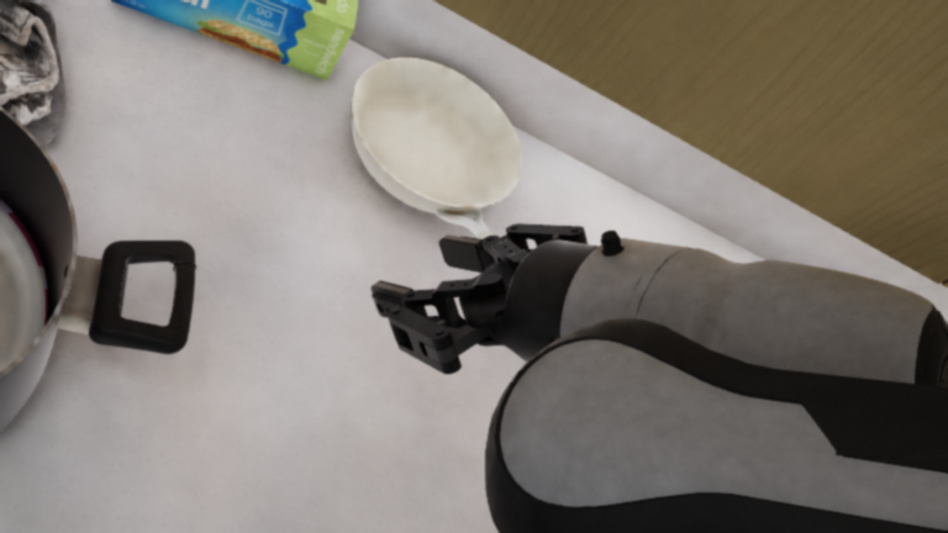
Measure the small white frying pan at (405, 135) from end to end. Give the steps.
Real size ~ 16.6 cm
Edges: (351, 99), (518, 179)
Apparent size = sqrt((518 - 351)**2 + (179 - 99)**2) = 185 px
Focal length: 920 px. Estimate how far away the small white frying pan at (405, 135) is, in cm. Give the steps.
Depth = focal length * real size / apparent size = 920 * 16.6 / 185 = 82.6 cm
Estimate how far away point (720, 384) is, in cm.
31.3
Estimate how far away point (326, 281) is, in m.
0.73
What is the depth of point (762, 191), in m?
0.95
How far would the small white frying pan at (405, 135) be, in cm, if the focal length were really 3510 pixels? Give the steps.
Depth = focal length * real size / apparent size = 3510 * 16.6 / 185 = 315.0 cm
